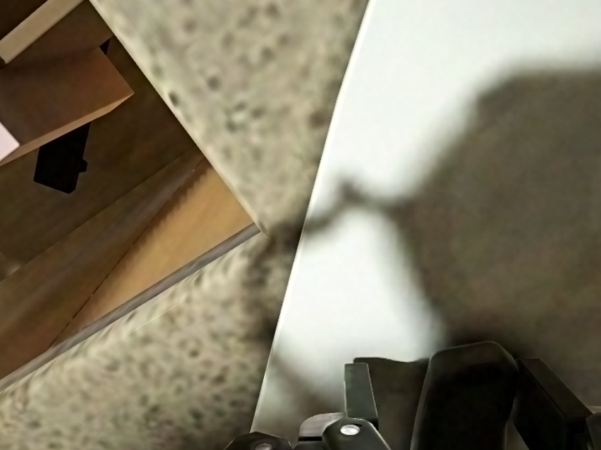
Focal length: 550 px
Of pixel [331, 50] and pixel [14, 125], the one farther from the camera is pixel [14, 125].
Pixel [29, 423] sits 19.2 cm from the camera.
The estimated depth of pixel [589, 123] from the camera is 13.6 cm.
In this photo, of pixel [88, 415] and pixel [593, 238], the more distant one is pixel [88, 415].
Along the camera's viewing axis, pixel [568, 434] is 12.2 cm out.
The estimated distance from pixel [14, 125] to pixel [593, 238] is 18.9 cm.
